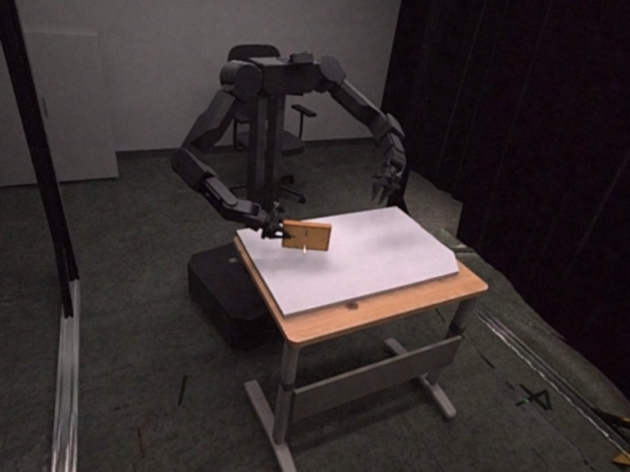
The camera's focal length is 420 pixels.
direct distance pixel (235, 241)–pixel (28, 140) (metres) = 1.10
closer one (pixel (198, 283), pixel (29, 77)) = pixel (29, 77)
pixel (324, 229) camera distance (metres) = 1.48
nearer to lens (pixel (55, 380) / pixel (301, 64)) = pixel (301, 64)
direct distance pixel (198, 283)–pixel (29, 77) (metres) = 1.16
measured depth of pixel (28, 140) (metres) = 1.89
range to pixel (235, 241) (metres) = 1.65
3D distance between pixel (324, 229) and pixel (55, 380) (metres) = 1.38
